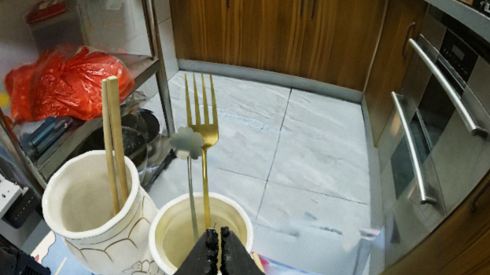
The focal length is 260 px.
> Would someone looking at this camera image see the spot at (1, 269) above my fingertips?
No.
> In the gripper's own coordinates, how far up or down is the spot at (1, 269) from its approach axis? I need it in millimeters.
Go 77 mm down.
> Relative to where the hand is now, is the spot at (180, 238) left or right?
Left, I think.
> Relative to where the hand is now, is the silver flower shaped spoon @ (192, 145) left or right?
Left, I think.
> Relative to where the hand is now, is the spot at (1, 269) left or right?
Left, I think.
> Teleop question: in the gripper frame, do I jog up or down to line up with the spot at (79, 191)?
Move the gripper down.
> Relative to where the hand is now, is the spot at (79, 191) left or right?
Left, I think.
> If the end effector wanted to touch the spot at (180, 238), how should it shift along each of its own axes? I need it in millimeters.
You'd move 39 mm left, 120 mm down and 130 mm forward.
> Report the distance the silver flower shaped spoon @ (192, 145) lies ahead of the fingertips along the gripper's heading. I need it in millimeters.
Roughly 123 mm.
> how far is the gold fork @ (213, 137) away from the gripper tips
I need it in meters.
The gold fork @ (213, 137) is 0.127 m away.
